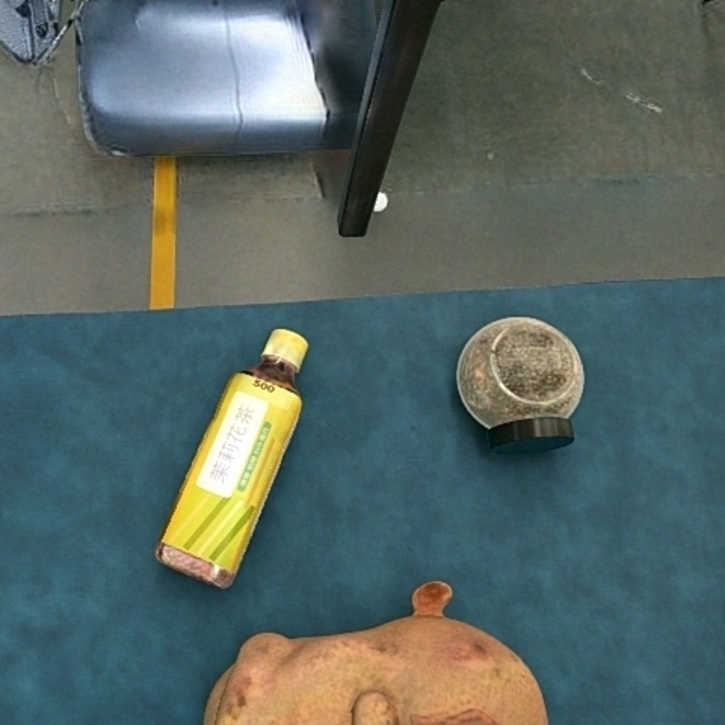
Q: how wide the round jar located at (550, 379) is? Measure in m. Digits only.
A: 0.094
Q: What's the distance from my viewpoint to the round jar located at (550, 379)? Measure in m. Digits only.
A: 0.566
